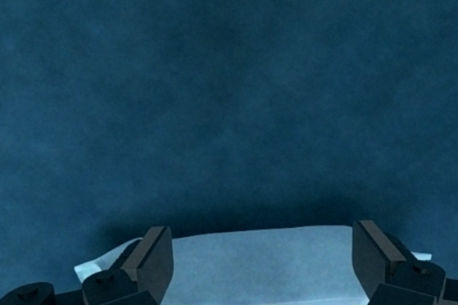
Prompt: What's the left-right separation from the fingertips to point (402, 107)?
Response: 7.9 cm right

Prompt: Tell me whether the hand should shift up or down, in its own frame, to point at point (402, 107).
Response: Up

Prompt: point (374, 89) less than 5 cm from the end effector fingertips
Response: Nope

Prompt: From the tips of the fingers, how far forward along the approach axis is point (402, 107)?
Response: 6.1 cm

